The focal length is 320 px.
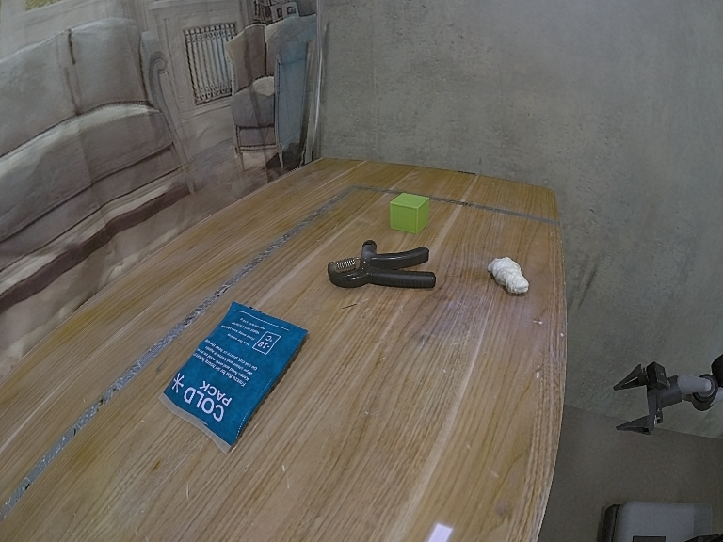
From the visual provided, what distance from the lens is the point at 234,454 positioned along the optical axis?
244 millimetres

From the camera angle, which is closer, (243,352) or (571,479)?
(243,352)

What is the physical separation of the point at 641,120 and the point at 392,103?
0.687m

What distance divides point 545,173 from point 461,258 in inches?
18.27

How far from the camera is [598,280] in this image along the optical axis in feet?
2.512

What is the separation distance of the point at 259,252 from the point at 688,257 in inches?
43.90

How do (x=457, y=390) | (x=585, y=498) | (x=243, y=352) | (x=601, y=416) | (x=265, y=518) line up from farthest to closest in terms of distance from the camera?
1. (x=601, y=416)
2. (x=585, y=498)
3. (x=243, y=352)
4. (x=457, y=390)
5. (x=265, y=518)

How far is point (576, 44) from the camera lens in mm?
485

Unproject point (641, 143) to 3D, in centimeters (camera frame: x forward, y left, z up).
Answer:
(51.8, -69.3, 31.6)

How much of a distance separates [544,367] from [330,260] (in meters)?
0.343

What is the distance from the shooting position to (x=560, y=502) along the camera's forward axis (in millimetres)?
745

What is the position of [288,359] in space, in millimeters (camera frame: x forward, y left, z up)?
(322, 78, -95)

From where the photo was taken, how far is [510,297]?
0.397 m

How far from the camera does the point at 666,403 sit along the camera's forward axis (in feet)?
1.164

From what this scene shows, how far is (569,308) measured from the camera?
864 millimetres

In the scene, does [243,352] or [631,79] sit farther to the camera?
[631,79]

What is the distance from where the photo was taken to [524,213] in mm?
603
